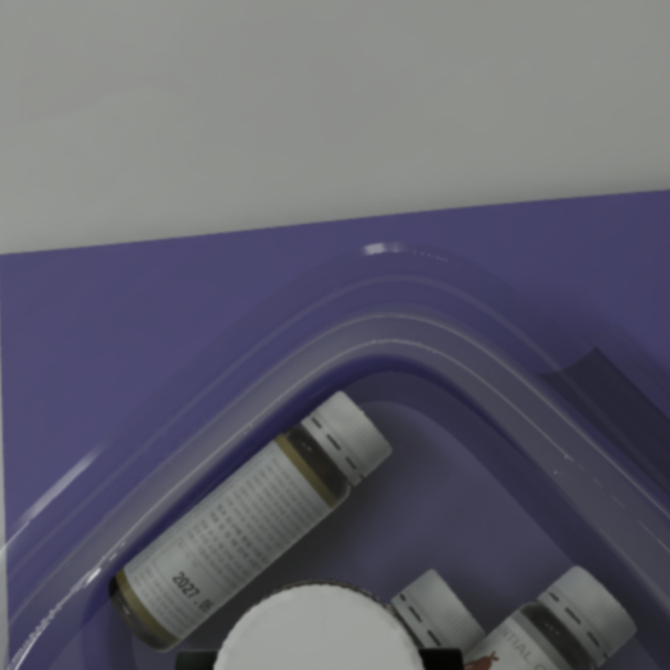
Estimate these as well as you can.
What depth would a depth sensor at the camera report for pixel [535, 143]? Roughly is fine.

28cm

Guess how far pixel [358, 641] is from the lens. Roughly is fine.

9cm

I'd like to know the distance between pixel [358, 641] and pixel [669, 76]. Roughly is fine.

24cm

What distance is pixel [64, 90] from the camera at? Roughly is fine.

28cm

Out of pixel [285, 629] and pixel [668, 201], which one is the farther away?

Pixel [668, 201]

